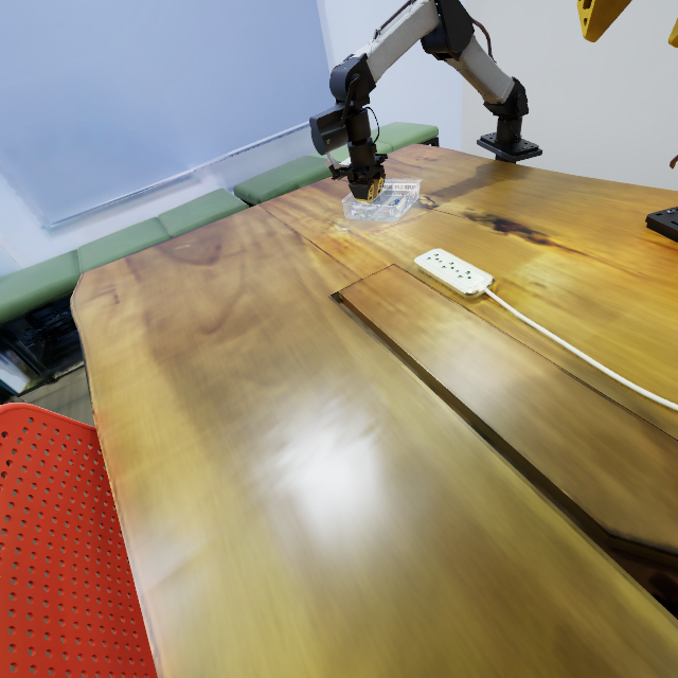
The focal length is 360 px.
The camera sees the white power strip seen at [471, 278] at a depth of 57.4cm.
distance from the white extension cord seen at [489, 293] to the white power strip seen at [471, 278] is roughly 4.2cm
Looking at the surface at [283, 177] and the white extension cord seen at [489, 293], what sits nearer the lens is the white extension cord seen at [489, 293].
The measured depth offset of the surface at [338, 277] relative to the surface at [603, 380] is 27.7cm.
